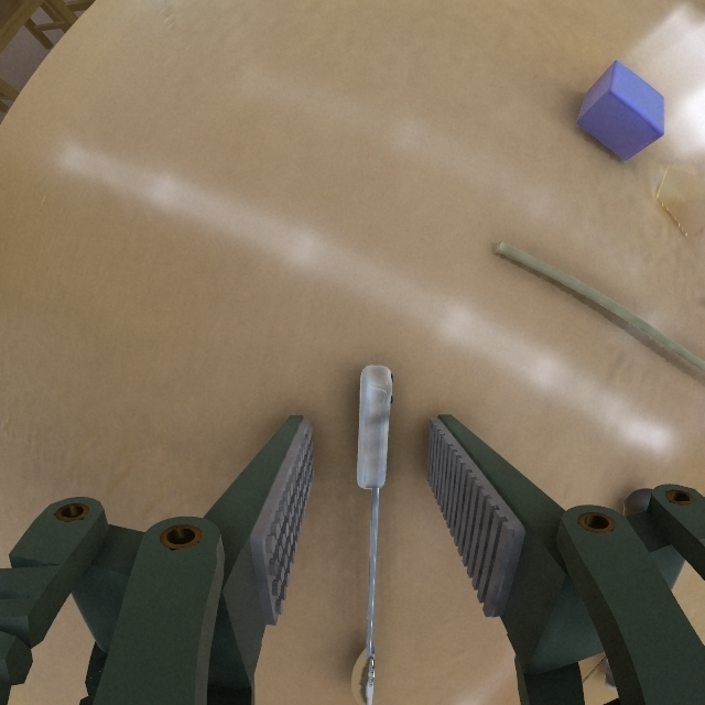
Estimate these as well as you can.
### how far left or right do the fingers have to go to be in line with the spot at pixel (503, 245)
Right: 47 millimeters

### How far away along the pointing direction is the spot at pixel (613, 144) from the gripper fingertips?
About 13 millimeters

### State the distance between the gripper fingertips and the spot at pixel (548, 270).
About 89 millimeters

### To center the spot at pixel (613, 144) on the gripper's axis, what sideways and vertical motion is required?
Right: 111 millimeters, then up: 125 millimeters

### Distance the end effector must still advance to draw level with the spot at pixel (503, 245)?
About 7 millimeters

